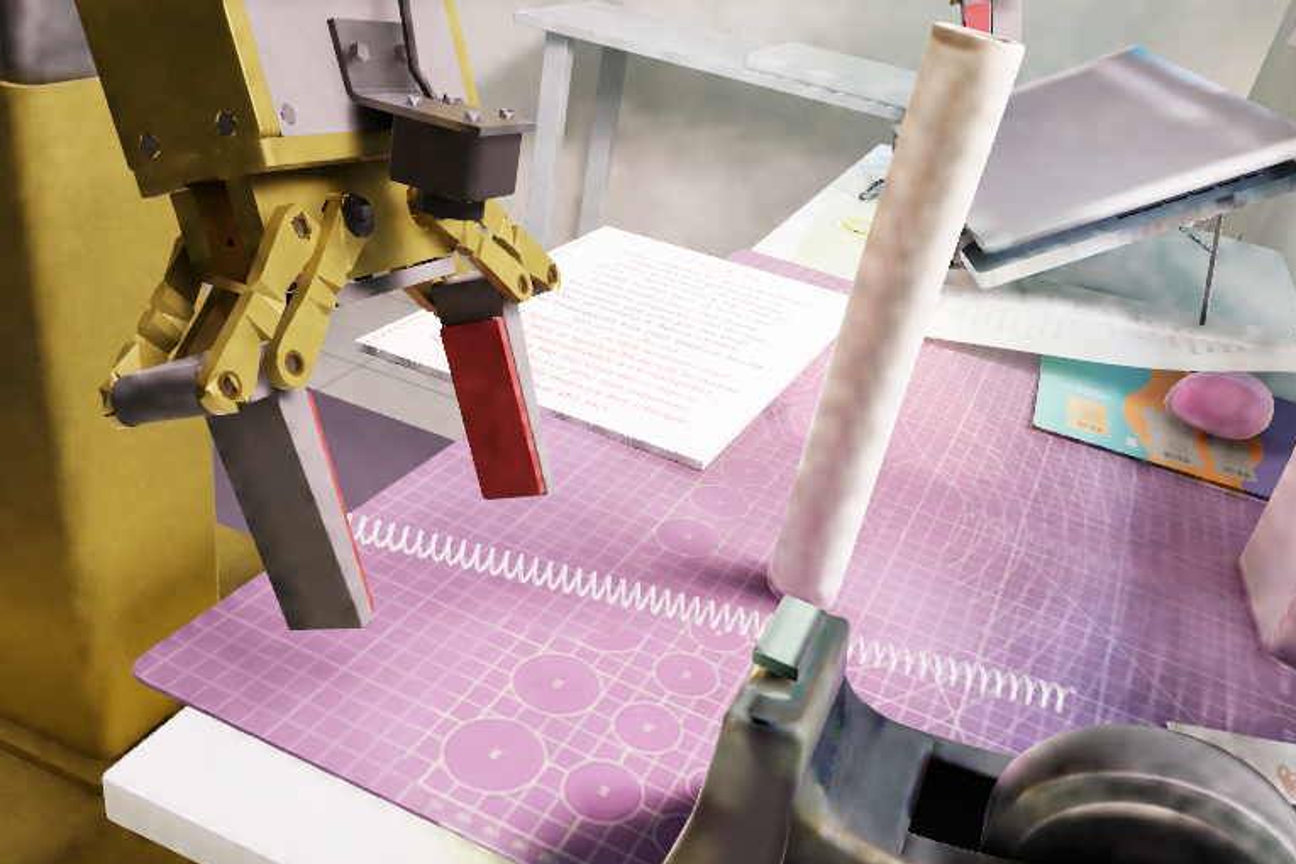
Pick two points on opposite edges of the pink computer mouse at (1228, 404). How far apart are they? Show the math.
Real size ≈ 6.8 cm
Edges: (1165, 404), (1273, 404)
Size in the image = 1273 - 1165 = 108 px
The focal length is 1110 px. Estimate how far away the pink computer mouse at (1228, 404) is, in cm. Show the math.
Depth = focal length × real size / size in the image = 1110 × 6.8 / 108 = 69.9 cm
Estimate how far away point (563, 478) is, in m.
0.52
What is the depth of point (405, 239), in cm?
29.1
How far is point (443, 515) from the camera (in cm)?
47.8
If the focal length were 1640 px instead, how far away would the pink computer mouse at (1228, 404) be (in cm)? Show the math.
Depth = focal length × real size / size in the image = 1640 × 6.8 / 108 = 103.3 cm
